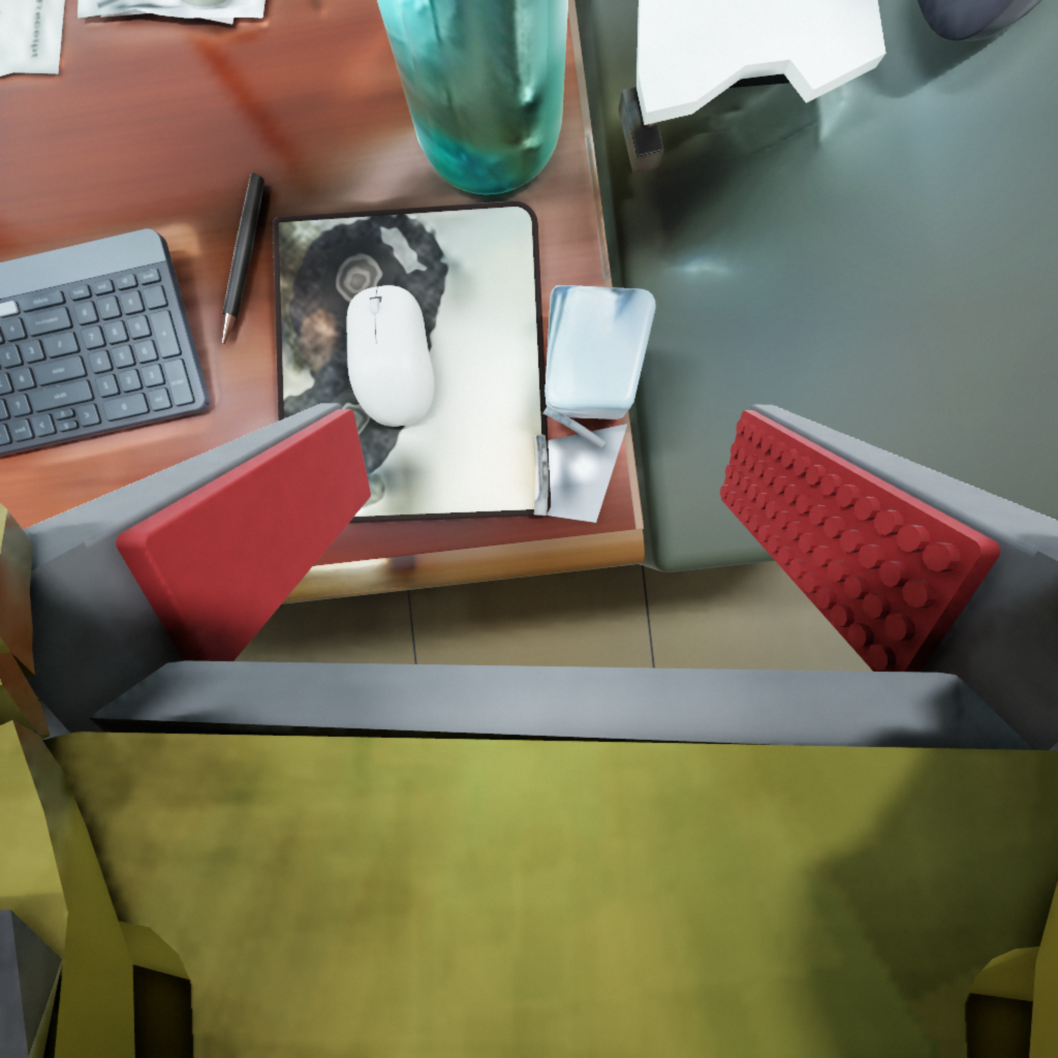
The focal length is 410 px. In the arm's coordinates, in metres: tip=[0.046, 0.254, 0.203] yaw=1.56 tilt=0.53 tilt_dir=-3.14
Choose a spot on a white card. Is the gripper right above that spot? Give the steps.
White card: pixel (576, 464)
Going straight down, the gripper lands at: (540, 499)
Gap right in the image ≈ 0.027 m
Gap up in the image ≈ 0.027 m
Image right, in the arm's axes = (cos(yaw), sin(yaw)) = (cos(1.56), sin(1.56)) = (0.011, 1.000)
Image up, in the arm's axes = (-sin(yaw), cos(yaw)) = (-1.000, 0.011)
Move = gap right · image right + gap up · image up = 0.027 · (0.011, 1.000) + 0.027 · (-1.000, 0.011) = (-0.027, 0.027) m
Target = tip + move = (0.046, 0.254) + (-0.027, 0.027) = (0.019, 0.281) m
Distance to move = √((-0.027)² + 0.027²) = 0.038 m
Lined up (within 0.02 m)? 0.038 ≥ 0.02, so no
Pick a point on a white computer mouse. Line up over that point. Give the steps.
White computer mouse: pixel (400, 379)
Going straight down, the gripper lands at: (540, 499)
Gap right in the image ≈ -0.099 m
Gap up in the image ≈ 0.081 m
Image right, in the arm's axes = (cos(yaw), sin(yaw)) = (cos(1.56), sin(1.56)) = (0.011, 1.000)
Image up, in the arm's axes = (-sin(yaw), cos(yaw)) = (-1.000, 0.011)
Move = gap right · image right + gap up · image up = -0.099 · (0.011, 1.000) + 0.081 · (-1.000, 0.011) = (-0.082, -0.098) m
Target = tip + move = (0.046, 0.254) + (-0.082, -0.098) = (-0.036, 0.156) m
Distance to move = √((-0.082)² + (-0.098)²) = 0.128 m
Lined up to begin with (within 0.02 m)? 0.128 ≥ 0.02, so no
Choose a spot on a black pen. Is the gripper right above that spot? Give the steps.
Black pen: pixel (255, 182)
Going straight down, the gripper lands at: (540, 499)
Gap right in the image ≈ -0.221 m
Gap up in the image ≈ 0.243 m
Image right, in the arm's axes = (cos(yaw), sin(yaw)) = (cos(1.56), sin(1.56)) = (0.011, 1.000)
Image up, in the arm's axes = (-sin(yaw), cos(yaw)) = (-1.000, 0.011)
Move = gap right · image right + gap up · image up = -0.221 · (0.011, 1.000) + 0.243 · (-1.000, 0.011) = (-0.245, -0.218) m
Target = tip + move = (0.046, 0.254) + (-0.245, -0.218) = (-0.199, 0.036) m
Distance to move = √((-0.245)² + (-0.218)²) = 0.328 m
Lined up (within 0.02 m)? 0.328 ≥ 0.02, so no
